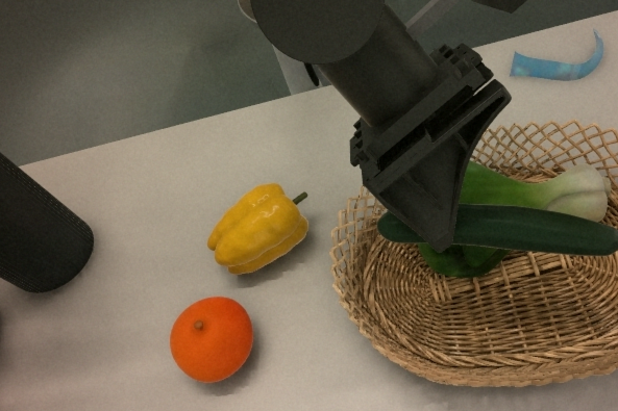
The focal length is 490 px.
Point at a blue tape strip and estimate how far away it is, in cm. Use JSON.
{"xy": [557, 68], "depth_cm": 56.7}
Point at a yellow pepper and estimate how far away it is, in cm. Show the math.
Location: (257, 238)
Edge pixels: (217, 263), (304, 191)
Size in pixels = √((304 − 217)² + (263 − 191)²) = 113 px
True size ≈ 11.2 cm
Depth = focal length × true size / size in pixels = 490 × 11.2 / 113 = 48.6 cm
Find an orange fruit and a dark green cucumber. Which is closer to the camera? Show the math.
Orange fruit: at (209, 349), depth ≈ 41.8 cm
Dark green cucumber: at (586, 241), depth ≈ 33.5 cm
Compare the depths: 33.5 < 41.8
Answer: dark green cucumber
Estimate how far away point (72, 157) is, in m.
0.650
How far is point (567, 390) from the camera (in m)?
0.398
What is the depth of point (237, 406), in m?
0.439
